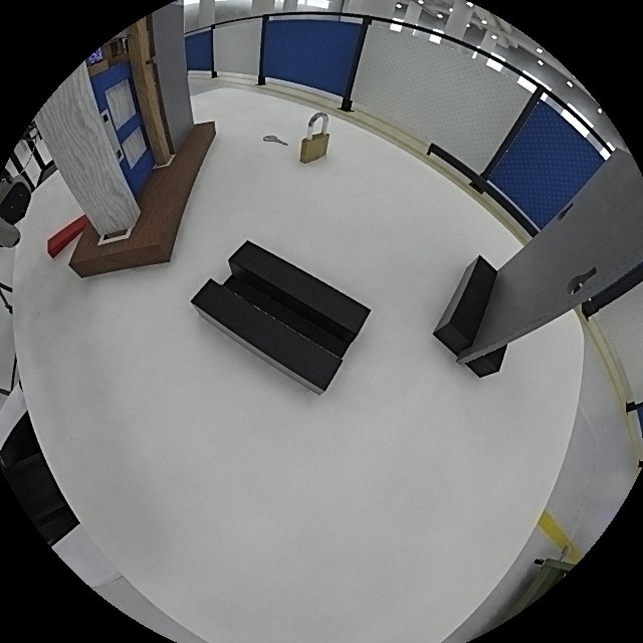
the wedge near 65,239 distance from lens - 15.8 cm.
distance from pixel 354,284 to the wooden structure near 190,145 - 26.4 cm.
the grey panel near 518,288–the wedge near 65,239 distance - 44.9 cm.
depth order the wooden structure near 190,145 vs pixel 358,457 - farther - The wooden structure near 190,145.
